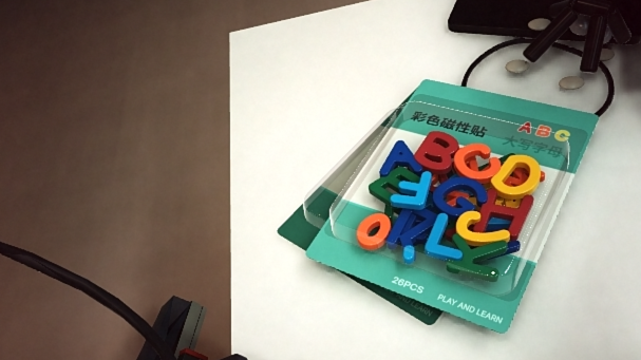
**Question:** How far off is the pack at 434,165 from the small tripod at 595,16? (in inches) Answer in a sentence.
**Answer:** The distance of the small tripod at 595,16 from the pack at 434,165 is about 7.5 inches.

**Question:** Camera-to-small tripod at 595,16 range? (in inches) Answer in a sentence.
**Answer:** The small tripod at 595,16 has a depth from the camera of 18.8 inches.

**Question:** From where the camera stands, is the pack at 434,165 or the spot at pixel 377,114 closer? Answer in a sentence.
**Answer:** In the comparison between the pack at 434,165 and the spot at pixel 377,114, the closer to the camera is the pack at 434,165.

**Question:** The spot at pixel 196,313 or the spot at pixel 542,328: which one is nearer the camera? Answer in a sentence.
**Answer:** Comparing how far the spot at pixel 196,313 and the spot at pixel 542,328 are from the camera, the nearer is the spot at pixel 196,313.

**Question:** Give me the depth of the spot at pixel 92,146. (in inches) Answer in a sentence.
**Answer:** The distance from the camera to the spot at pixel 92,146 is 69.4 inches.

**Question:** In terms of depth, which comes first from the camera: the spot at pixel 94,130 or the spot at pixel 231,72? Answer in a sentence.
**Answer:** Between the spot at pixel 94,130 and the spot at pixel 231,72, the one more in the foreground is the spot at pixel 231,72.

